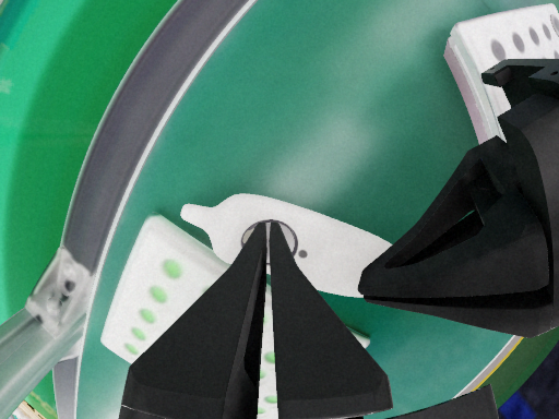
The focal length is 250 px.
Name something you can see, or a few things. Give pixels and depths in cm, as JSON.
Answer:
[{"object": "post", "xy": [69, 286], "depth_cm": 12.8}]

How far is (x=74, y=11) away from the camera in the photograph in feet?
0.342

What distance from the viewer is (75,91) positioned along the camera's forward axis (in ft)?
0.394

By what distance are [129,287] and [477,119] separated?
8.87 inches

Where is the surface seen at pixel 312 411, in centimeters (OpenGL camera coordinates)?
(0.5, -3.1, -2.9)

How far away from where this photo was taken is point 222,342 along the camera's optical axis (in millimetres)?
42

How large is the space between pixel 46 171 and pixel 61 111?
48mm

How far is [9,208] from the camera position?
0.139 m

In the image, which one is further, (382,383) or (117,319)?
(117,319)

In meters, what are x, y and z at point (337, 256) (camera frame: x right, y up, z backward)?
(0.026, -0.021, -0.110)

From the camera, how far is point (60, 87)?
11.9 centimetres

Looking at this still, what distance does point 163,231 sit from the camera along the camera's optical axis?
4.74 inches

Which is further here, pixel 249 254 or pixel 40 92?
pixel 40 92

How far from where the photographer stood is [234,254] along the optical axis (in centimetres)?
11.1

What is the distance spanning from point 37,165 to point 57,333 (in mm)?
128

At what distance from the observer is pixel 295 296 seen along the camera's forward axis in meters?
0.056

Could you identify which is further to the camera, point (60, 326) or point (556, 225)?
point (60, 326)

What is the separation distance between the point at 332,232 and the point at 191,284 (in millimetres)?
79
